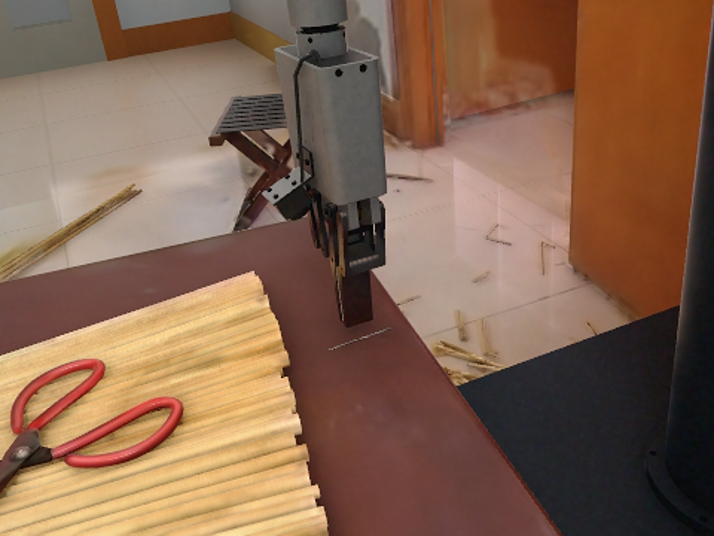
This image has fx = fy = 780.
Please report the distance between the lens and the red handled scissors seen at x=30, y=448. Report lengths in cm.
52.1cm.
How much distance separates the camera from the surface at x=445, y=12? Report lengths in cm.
233.1cm.
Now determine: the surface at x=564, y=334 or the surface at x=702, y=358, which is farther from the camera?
The surface at x=564, y=334.
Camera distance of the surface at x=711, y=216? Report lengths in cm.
57.0cm.
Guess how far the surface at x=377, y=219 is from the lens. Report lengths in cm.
54.6cm.
